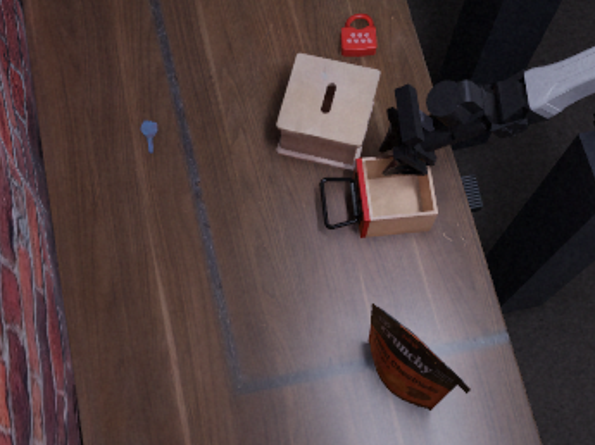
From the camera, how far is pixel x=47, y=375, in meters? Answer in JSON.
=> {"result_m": 1.25}
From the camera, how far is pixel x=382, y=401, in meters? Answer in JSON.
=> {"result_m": 1.39}
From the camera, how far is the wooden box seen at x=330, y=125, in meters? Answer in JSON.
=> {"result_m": 1.43}
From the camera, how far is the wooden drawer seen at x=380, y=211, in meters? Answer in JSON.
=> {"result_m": 1.50}
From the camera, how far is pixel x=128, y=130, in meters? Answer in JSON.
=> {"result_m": 1.55}
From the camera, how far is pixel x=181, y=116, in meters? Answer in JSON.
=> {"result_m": 1.56}
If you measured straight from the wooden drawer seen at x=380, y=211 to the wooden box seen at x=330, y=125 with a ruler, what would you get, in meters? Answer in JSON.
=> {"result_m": 0.18}
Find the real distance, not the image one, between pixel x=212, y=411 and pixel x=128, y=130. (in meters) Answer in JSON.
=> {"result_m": 0.55}
